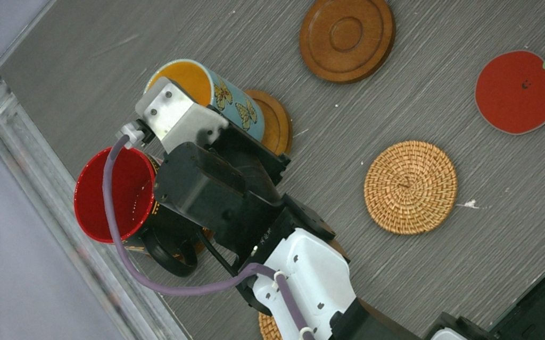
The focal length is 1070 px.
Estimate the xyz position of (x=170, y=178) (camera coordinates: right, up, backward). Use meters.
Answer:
(-0.083, -0.007, -0.874)

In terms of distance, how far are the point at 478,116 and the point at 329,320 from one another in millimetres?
466

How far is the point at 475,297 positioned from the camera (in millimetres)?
1030

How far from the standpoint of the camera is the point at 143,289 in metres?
1.235

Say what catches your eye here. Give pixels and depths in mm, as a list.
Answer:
- brown wood coaster [347,34]: 1155 mm
- light tan coaster [425,193]: 1069 mm

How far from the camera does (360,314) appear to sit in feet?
2.057

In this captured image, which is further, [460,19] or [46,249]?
[46,249]

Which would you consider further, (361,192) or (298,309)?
(361,192)

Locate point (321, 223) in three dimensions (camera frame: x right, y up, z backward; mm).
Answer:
(39, -43, -854)

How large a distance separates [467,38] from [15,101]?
2.037ft

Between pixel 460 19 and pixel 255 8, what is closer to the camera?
pixel 460 19

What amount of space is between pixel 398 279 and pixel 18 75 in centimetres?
59.6

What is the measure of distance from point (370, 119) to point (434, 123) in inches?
2.82

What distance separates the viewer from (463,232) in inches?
41.33

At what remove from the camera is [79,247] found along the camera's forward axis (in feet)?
4.421

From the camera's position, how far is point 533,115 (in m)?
1.040

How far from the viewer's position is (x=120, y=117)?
1285 mm

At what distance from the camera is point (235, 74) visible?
1220 millimetres
